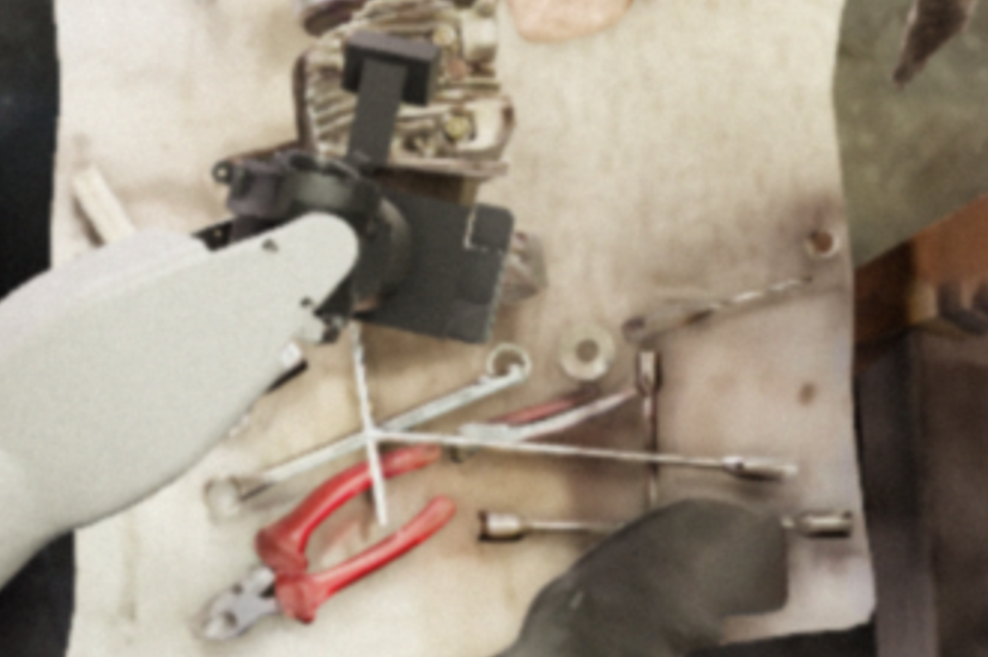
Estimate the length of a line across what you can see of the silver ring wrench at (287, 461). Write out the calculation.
Physical size ≈ 9.7 cm
Endpoints: (203, 504), (345, 433)
Size in pixels = √((345 − 203)² + (504 − 433)²) = 159 px
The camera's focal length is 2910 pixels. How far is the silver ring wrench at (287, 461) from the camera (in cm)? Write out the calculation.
Distance = focal length × physical size ÷ size in pixels = 2910 × 9.7 ÷ 159 = 177.5 cm
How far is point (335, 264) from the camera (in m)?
1.240
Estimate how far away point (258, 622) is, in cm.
179.0
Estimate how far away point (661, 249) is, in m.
1.816
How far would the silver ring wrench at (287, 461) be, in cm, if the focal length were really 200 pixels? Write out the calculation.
Distance = focal length × physical size ÷ size in pixels = 200 × 9.7 ÷ 159 = 12.2 cm
